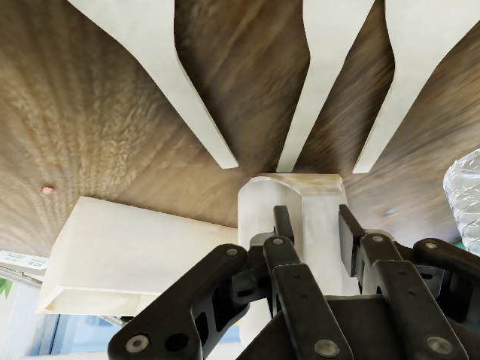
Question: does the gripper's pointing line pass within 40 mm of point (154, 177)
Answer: Nope

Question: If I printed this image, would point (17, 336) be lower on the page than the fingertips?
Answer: Yep

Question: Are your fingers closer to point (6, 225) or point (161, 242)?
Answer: point (161, 242)

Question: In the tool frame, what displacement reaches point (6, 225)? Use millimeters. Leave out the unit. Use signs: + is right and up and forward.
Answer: -235, -44, 86

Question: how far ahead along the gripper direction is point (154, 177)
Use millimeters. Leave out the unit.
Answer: 39

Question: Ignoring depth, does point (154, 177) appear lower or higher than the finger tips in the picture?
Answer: Higher

